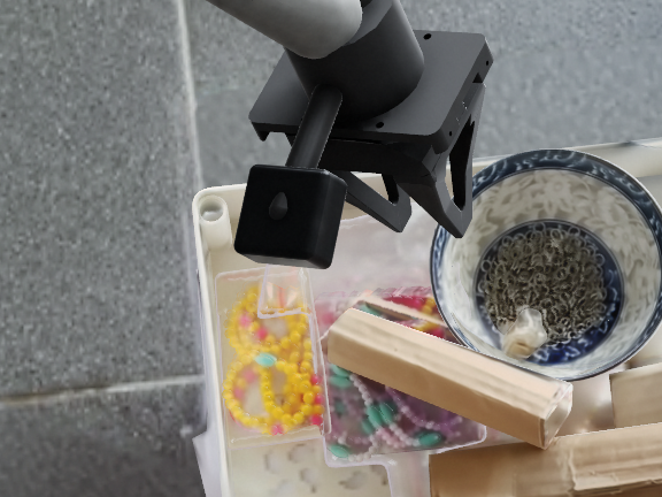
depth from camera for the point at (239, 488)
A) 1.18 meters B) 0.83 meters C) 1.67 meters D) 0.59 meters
C)
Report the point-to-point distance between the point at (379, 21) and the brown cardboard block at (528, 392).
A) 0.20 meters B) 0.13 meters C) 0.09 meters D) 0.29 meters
A)
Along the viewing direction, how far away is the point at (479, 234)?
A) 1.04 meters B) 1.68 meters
B)
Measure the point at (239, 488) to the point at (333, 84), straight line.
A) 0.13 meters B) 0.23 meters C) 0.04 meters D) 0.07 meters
B)
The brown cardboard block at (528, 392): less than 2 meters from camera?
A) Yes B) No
A)
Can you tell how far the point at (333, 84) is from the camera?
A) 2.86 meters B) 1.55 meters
B)
